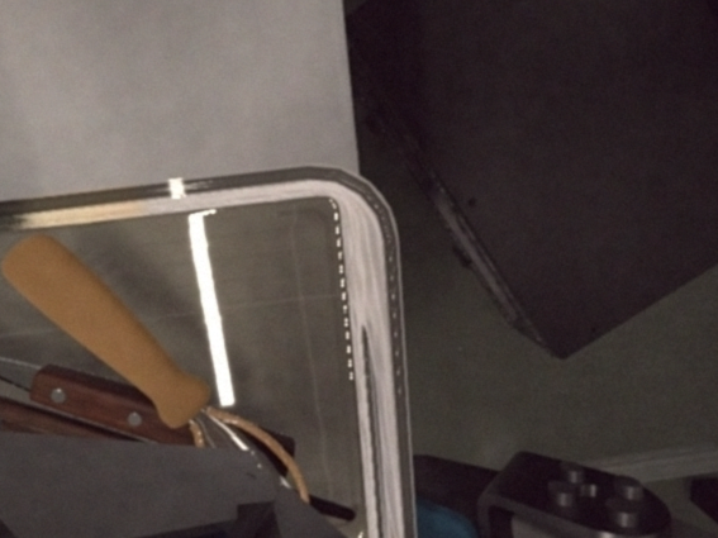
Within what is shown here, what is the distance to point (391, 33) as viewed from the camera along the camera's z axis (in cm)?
38.5

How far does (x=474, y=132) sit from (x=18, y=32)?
0.409 meters

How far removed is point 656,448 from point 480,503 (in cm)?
130.9

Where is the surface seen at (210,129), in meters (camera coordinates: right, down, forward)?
(-0.056, -0.051, 0.120)

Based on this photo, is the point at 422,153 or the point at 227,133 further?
the point at 422,153

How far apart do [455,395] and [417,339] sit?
191 mm

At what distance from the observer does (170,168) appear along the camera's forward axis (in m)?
0.121

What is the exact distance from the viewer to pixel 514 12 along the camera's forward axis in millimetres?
395

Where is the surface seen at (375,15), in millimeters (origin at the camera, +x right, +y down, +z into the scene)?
(14, -283, 379)

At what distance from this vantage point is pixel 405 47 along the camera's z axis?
390 mm

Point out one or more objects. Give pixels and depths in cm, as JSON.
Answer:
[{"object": "orange utensil", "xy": [113, 334], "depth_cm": 10.5}, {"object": "fork", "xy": [104, 396], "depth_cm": 11.1}]

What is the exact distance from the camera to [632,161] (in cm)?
44.6

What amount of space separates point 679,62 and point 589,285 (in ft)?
0.891

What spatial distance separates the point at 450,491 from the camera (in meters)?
0.076

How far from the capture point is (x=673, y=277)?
0.486 metres

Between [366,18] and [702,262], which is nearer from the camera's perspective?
[366,18]

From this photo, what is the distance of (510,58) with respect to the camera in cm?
40.5

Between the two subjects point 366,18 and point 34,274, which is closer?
point 34,274
